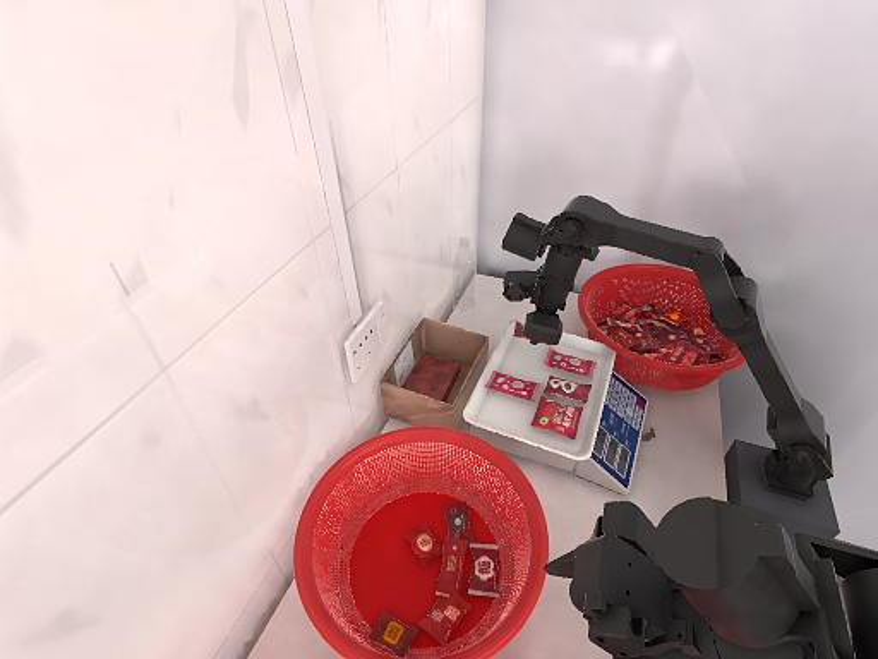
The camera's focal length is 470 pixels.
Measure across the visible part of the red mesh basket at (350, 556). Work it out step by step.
Physical size ≈ 34.2 cm
Edge pixels: (293, 542), (548, 542)
Size in the image = 548 - 293 = 255 px
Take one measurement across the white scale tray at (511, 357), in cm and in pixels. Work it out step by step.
Physical size ≈ 22.4 cm
Edge pixels: (485, 366), (603, 406)
Size in the image = √((603 - 485)² + (406 - 366)²) = 125 px
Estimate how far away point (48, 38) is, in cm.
29.2
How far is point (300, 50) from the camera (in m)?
0.500
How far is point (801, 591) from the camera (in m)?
0.251
